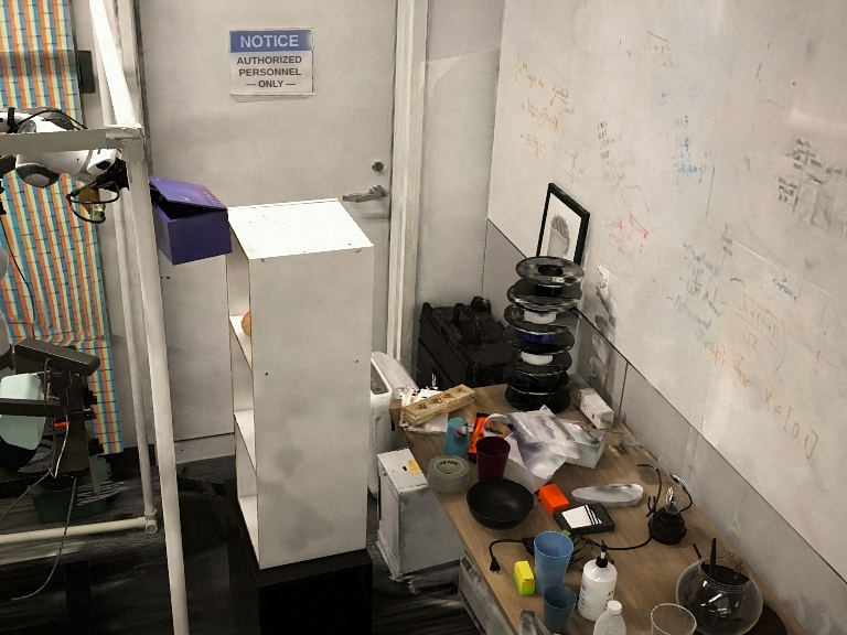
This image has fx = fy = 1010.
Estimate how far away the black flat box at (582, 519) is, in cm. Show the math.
Physical size ≈ 13.6 cm
Opposite edges: (557, 523), (609, 516)
Apparent size = √((609 − 557)² + (523 − 516)²) = 52 px
Depth = focal length × physical size / apparent size = 1010 × 13.6 / 52 = 264.2 cm
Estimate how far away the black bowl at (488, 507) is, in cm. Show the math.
Physical size ≈ 16.6 cm
Opposite edges: (467, 504), (533, 504)
Apparent size = 533 − 467 = 66 px
Depth = focal length × physical size / apparent size = 1010 × 16.6 / 66 = 254.0 cm
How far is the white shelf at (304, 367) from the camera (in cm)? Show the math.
Physical size ≈ 95.8 cm
Opposite edges: (297, 201), (314, 558)
Apparent size = √((314 − 297)² + (558 − 201)²) = 357 px
Depth = focal length × physical size / apparent size = 1010 × 95.8 / 357 = 271.0 cm
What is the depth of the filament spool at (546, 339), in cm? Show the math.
Physical size ≈ 20.3 cm
Opposite edges: (504, 336), (573, 342)
Apparent size = √((573 − 504)² + (342 − 336)²) = 69 px
Depth = focal length × physical size / apparent size = 1010 × 20.3 / 69 = 297.1 cm
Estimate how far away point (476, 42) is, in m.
3.49
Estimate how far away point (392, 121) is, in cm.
366.0
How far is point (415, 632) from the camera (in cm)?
316.7
